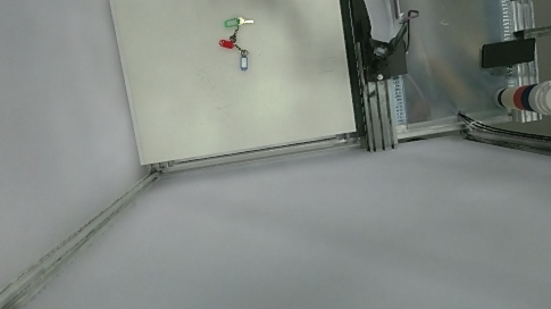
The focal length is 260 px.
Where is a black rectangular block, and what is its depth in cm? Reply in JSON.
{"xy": [509, 49], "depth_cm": 80.8}
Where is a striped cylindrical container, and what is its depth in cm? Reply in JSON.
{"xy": [547, 92], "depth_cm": 68.3}
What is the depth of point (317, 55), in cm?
83.2
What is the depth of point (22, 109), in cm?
45.5
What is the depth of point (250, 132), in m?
0.854
